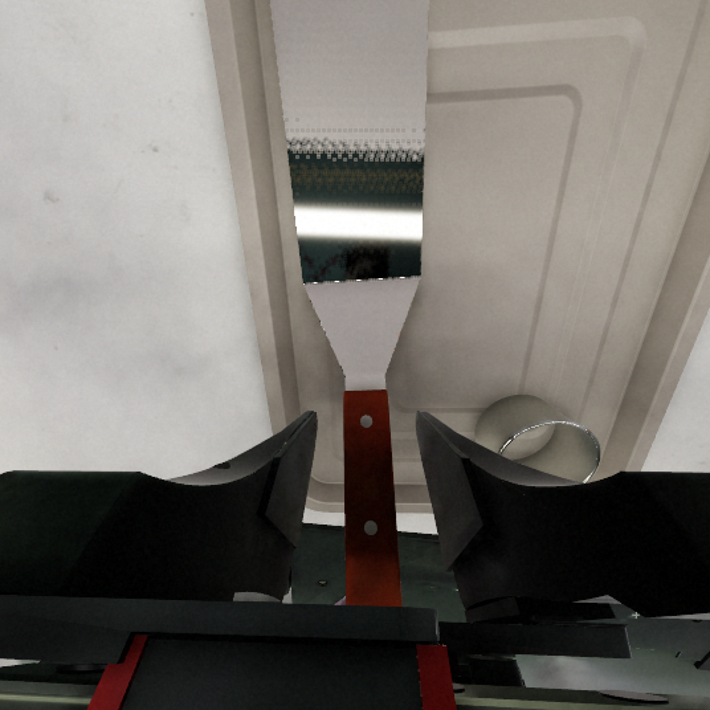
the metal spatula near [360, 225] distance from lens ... 6 inches
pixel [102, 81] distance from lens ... 5 inches
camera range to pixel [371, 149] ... 5 inches
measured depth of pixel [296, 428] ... 4 inches
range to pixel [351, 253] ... 6 inches
